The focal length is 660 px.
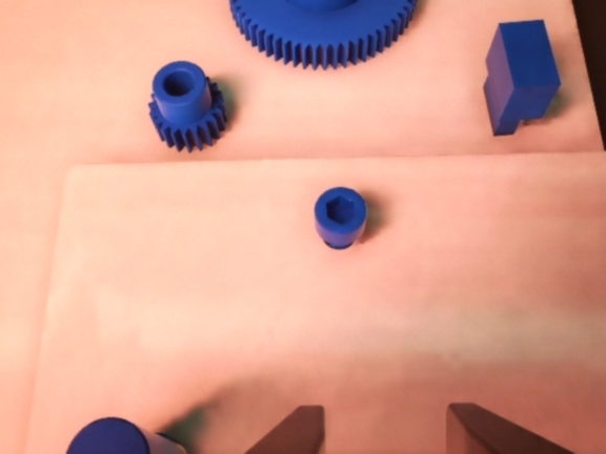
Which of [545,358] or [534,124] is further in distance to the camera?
[534,124]

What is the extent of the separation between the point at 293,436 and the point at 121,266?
0.10 meters

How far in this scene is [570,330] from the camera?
161 mm

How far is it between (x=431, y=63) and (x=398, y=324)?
0.09m

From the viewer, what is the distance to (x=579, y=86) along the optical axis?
0.669ft

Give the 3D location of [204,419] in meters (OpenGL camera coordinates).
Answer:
(-0.023, -0.045, -0.154)

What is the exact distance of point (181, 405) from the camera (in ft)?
0.51

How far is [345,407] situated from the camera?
0.15 m

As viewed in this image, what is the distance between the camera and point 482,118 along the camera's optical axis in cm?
20.0

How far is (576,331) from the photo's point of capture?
160 millimetres

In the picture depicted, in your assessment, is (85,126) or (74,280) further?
(85,126)

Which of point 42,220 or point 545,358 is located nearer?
point 545,358

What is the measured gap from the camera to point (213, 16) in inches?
8.60

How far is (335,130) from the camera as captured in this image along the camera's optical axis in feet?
0.66

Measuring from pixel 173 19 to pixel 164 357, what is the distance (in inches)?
4.60

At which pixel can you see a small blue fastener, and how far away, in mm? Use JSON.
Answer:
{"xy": [339, 231], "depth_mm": 157}

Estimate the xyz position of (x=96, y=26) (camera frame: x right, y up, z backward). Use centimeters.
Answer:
(-6.9, 6.7, -21.8)

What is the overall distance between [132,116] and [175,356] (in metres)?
0.08
